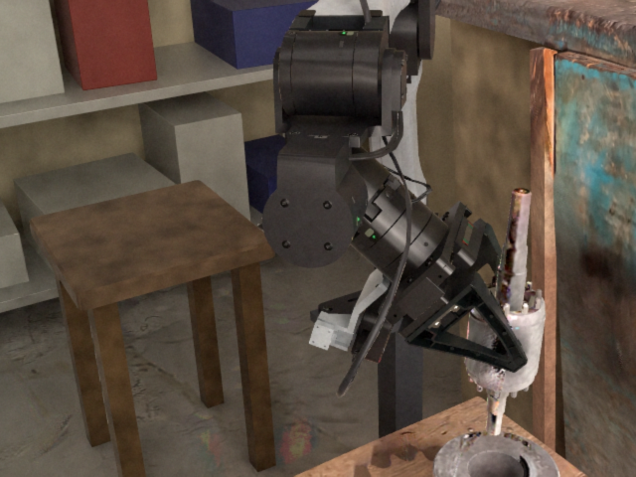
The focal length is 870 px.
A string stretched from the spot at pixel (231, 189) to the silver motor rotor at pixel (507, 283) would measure 66 inches.
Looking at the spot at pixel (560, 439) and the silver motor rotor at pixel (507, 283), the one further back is the spot at pixel (560, 439).
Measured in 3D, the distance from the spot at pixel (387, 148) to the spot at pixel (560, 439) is 33 inches.
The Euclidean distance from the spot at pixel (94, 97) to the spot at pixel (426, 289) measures 59 inches.
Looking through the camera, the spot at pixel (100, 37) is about 77 inches away.
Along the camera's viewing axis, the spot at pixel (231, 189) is 88 inches out.
